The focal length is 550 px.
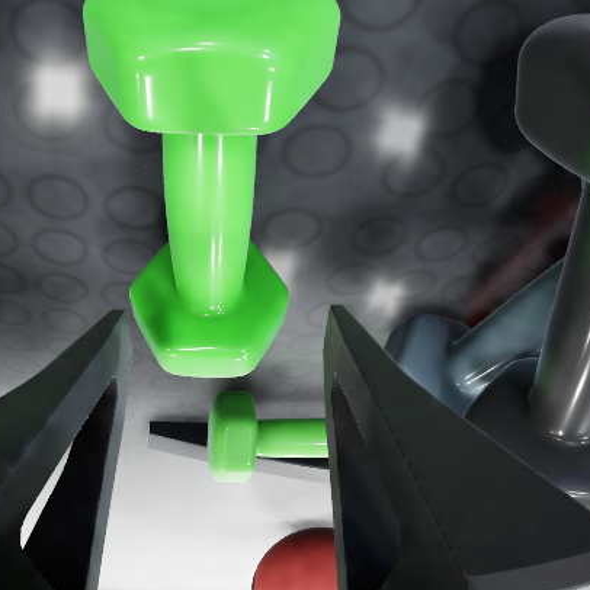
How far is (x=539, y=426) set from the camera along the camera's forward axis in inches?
8.13

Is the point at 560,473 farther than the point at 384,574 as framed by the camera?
Yes

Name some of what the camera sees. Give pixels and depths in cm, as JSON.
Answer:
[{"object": "green dumbbell", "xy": [231, 41], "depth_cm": 10.1}, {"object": "grey dumbbell", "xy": [579, 77], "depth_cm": 11.6}]

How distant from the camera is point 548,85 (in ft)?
0.424

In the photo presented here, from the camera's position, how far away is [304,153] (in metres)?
0.204

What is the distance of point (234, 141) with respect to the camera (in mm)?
144

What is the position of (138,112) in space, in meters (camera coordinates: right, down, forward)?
(-0.034, -0.040, 0.112)

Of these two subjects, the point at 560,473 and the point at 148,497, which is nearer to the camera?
the point at 560,473

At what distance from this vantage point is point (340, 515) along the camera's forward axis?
0.324ft

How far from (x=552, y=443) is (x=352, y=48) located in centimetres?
16.9

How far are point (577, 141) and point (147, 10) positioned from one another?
4.30 inches

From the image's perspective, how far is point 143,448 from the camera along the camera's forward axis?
482 mm

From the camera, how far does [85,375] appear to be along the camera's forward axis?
0.086 meters

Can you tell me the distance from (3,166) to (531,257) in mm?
262

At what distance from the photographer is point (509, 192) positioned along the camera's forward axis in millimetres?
234

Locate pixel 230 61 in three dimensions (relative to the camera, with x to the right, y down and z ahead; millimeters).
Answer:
(-13, -47, 103)

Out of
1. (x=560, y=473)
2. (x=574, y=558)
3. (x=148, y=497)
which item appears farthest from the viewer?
(x=148, y=497)

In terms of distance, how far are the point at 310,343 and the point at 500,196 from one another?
14.5cm
